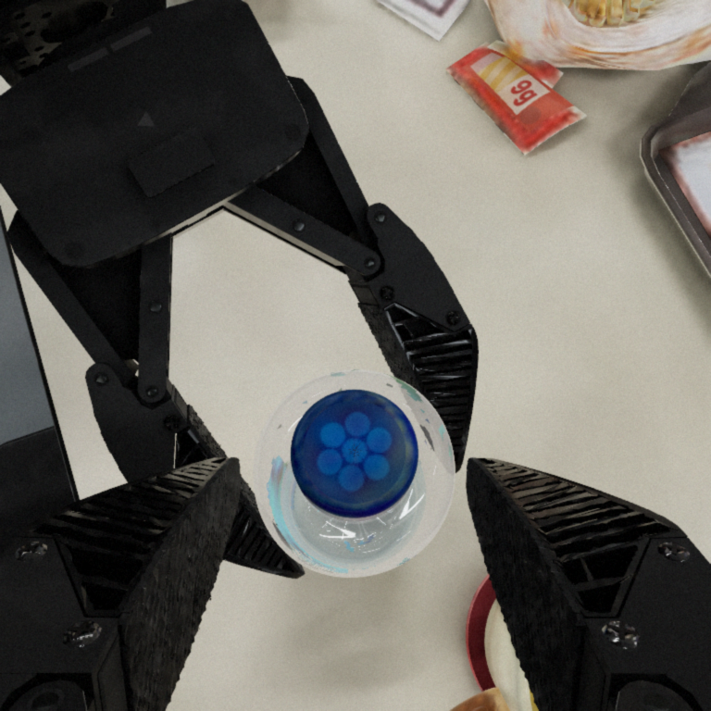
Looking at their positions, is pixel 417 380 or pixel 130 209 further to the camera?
pixel 417 380

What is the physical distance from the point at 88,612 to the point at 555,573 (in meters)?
0.07

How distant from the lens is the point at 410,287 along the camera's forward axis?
0.669 ft

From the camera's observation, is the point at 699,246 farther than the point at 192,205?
Yes

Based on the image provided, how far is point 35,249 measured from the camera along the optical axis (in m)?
0.18

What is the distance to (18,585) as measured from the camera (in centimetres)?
9.3

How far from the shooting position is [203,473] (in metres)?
0.14

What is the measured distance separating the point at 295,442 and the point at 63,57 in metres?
0.12

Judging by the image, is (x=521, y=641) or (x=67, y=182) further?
(x=67, y=182)

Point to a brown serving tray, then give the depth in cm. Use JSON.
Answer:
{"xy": [697, 113], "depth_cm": 40.6}

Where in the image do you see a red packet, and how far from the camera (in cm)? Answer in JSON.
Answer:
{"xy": [517, 84], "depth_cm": 42.3}

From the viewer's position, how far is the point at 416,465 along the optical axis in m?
0.15

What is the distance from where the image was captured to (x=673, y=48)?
0.39 meters

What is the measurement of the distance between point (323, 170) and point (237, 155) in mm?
36

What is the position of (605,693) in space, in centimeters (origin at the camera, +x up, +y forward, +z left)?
(-4.3, 7.9, -3.1)

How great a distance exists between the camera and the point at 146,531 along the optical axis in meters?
0.11

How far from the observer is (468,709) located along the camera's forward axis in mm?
284

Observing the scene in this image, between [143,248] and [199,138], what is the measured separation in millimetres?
37

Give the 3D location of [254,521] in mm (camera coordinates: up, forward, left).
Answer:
(-54, 203, 33)
